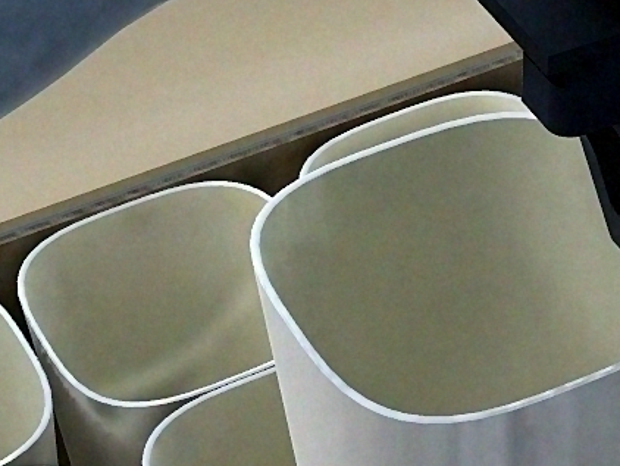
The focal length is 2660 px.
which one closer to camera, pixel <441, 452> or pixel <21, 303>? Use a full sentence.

Between pixel <441, 452> and pixel <21, 303>, the one closer to the camera is pixel <441, 452>.

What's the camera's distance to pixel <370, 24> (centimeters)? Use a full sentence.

The estimated depth of pixel <370, 24> from the camera is 114.8 cm.

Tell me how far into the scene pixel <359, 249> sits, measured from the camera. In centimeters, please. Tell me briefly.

The camera depth at pixel <359, 249> is 73.4 cm.

